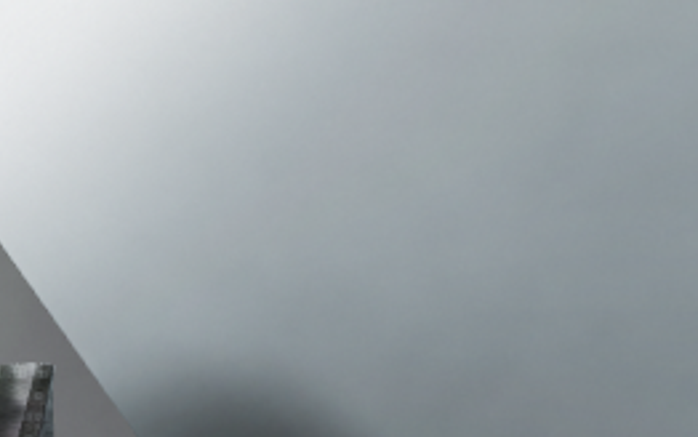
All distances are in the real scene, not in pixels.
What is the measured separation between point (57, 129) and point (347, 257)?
73 millimetres

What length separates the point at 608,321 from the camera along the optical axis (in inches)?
13.14

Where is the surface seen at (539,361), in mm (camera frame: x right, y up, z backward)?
(44, -34, -337)

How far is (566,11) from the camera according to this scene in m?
0.312

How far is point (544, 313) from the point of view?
0.333 metres

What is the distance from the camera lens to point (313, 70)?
31.5cm

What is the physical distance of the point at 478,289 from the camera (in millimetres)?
331

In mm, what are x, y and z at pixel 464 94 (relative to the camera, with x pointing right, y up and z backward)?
(25, 27, -317)

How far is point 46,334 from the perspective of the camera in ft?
1.594

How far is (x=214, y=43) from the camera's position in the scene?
0.313 meters

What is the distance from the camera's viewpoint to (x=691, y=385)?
339mm

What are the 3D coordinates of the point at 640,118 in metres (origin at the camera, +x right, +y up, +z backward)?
(0.063, 0.022, -0.319)

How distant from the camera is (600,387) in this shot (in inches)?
13.34
